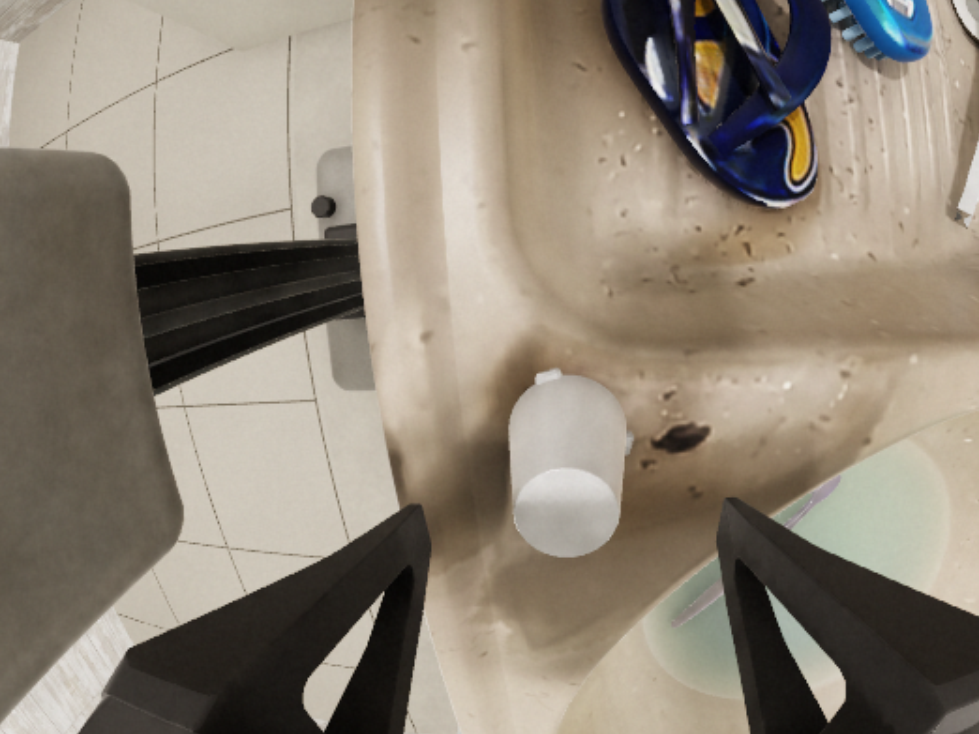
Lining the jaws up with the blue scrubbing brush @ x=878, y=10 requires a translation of 0.13 m right and 0.16 m up.
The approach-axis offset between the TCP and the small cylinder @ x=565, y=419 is 0.02 m.
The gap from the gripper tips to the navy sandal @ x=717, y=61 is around 0.18 m.
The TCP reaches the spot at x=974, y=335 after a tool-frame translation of 0.16 m right, 0.03 m up and 0.06 m forward.
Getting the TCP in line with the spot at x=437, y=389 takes 0.04 m left and 0.01 m up.
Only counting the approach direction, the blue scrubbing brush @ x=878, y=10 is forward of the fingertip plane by 0.12 m.
